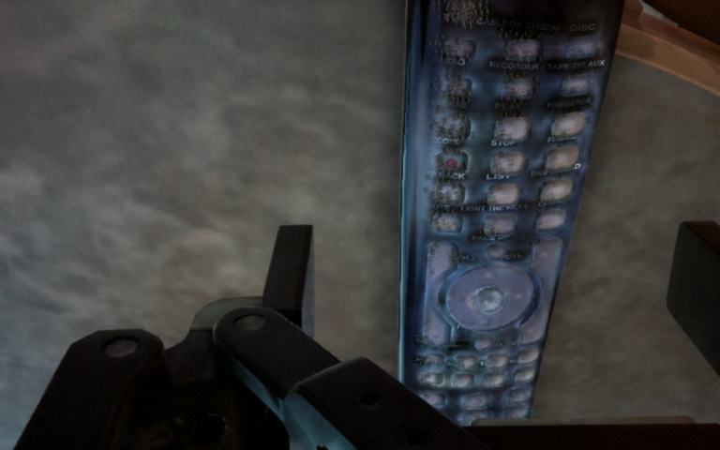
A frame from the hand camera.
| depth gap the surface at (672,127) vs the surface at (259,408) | 4 inches |
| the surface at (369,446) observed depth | 3 inches |
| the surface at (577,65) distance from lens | 7 inches |
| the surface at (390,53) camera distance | 8 inches |
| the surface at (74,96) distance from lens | 8 inches |
